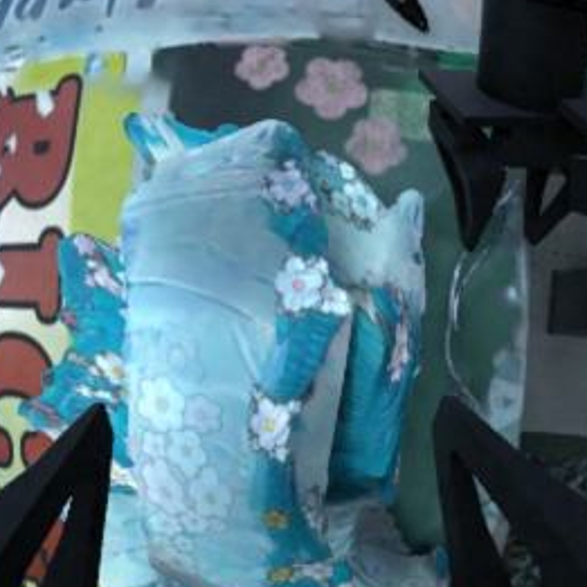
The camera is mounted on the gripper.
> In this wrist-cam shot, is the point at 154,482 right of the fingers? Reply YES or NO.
NO.
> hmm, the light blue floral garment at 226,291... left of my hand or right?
Left.
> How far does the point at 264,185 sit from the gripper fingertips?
11.5 centimetres.
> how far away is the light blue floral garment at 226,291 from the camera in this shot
20.1 centimetres.
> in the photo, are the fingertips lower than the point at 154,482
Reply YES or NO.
NO.
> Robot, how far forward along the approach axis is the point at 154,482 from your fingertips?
3.7 centimetres.
